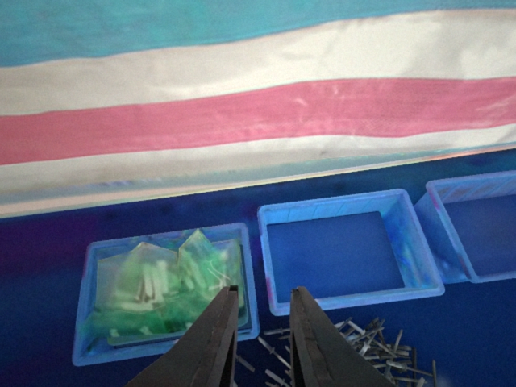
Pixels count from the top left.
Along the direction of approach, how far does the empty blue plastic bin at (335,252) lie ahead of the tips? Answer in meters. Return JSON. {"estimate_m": 0.16}
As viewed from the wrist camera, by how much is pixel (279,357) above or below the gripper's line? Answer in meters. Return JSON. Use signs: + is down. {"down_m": 0.16}
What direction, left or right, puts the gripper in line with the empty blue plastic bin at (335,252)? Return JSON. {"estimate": "right"}
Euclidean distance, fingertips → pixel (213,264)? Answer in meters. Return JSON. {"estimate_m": 0.15}
